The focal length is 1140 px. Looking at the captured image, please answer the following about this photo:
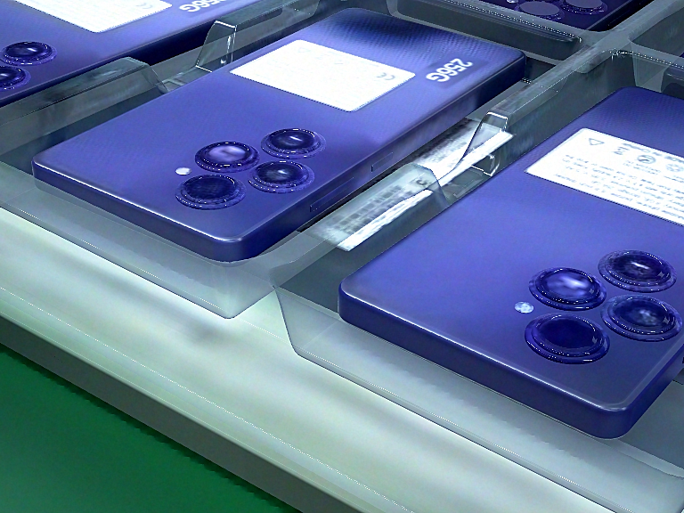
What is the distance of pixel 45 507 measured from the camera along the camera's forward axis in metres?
0.24

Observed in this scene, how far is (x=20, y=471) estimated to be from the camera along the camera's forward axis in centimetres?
25.3

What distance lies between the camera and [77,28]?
41.0cm

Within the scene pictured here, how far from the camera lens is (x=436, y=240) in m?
0.30

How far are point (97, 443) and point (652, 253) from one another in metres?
0.15

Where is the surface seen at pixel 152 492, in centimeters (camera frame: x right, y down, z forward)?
(-4.1, 5.2, 24.9)

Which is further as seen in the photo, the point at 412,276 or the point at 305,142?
the point at 305,142

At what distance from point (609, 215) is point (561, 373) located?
0.244 ft

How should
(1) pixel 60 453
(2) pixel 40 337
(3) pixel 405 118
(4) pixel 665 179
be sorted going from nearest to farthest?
1. (1) pixel 60 453
2. (2) pixel 40 337
3. (4) pixel 665 179
4. (3) pixel 405 118

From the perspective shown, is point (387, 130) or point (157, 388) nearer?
point (157, 388)

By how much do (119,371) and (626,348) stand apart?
0.386 feet

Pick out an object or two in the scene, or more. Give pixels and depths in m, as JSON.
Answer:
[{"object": "purple phone", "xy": [331, 134], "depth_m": 0.345}]

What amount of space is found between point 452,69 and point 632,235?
0.364 feet

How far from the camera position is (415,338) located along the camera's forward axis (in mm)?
268

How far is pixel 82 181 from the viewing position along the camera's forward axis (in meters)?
0.32

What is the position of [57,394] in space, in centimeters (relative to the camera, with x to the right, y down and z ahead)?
(-6.9, 3.3, 27.5)

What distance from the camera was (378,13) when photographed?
43.3 cm

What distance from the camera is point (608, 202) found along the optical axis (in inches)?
12.52
